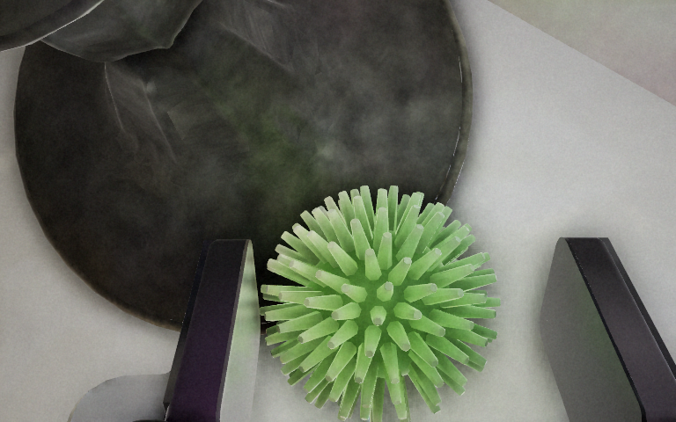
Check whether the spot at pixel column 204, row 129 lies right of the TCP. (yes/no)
no
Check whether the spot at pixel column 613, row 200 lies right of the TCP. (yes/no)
yes
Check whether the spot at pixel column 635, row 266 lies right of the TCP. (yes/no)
yes
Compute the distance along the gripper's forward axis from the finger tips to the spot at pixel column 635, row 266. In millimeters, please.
10 mm
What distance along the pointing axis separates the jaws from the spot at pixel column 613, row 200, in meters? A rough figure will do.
0.02 m
